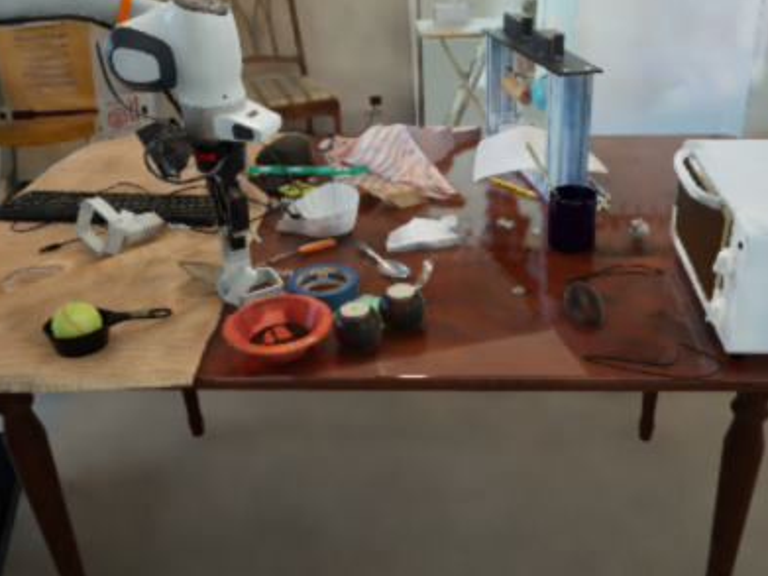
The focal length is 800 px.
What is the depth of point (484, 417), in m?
2.232
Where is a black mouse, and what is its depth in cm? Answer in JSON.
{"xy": [588, 309], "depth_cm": 117.4}
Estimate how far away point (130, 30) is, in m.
1.039
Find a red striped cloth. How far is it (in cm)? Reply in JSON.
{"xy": [409, 162], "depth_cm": 166.6}
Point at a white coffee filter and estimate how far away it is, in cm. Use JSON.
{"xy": [334, 209], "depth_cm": 150.7}
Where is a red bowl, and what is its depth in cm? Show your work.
Pixel: (283, 329)
Endpoints: (221, 329), (329, 329)
Size in pixels = 329 - 221 = 108 px
Actual size ≈ 14.9 cm
Distance = focal length × actual size / size in pixels = 800 × 14.9 / 108 = 110.4 cm
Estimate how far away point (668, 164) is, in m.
1.756
